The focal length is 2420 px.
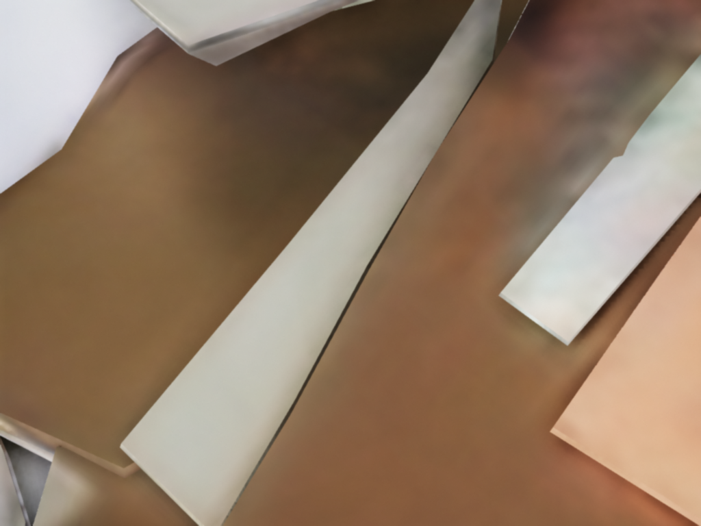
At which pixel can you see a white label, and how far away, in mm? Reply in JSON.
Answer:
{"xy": [580, 279], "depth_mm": 738}

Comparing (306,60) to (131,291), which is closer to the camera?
(131,291)

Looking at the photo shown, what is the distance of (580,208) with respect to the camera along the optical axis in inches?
29.45

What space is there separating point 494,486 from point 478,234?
78 millimetres

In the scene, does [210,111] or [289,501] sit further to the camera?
[210,111]

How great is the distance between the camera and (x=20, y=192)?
834 mm

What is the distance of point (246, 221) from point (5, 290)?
8.4cm

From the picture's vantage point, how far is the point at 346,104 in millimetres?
851

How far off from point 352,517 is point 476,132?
0.126m

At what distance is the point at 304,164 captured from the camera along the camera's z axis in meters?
0.837

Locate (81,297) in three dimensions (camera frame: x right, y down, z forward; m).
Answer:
(-0.090, 0.012, 0.808)

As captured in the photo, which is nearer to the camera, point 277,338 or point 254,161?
point 277,338

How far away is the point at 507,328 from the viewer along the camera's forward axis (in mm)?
741

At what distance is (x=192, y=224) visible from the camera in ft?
2.703

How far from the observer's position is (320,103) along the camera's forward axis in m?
0.852

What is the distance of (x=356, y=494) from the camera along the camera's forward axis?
0.736 m

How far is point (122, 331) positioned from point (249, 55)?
0.409ft

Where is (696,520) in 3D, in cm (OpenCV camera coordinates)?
(10.1, 7.5, 70.8)
